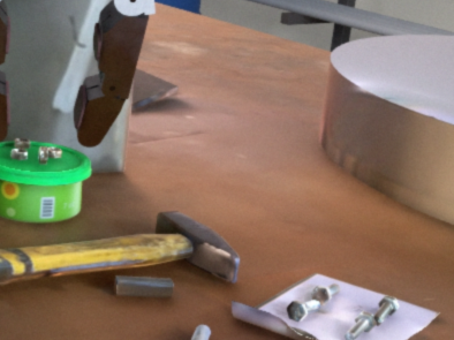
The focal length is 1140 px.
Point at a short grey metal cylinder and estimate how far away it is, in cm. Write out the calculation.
Pixel: (137, 282)
Edge pixels: (114, 285), (172, 288)
Size in pixels = sqrt((172 - 114)^2 + (288 - 285)^2) = 58 px
Actual size: about 4.2 cm
Depth = focal length * actual size / size in pixels = 1140 * 4.2 / 58 = 82.6 cm
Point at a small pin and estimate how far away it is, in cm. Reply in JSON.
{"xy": [201, 338], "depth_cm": 74.0}
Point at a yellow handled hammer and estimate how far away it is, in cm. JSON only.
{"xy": [168, 244], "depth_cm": 87.0}
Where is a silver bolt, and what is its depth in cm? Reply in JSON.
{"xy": [362, 318], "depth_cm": 79.9}
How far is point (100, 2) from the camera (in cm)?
103.4
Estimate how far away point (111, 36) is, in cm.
86.8
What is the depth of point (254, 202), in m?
1.06
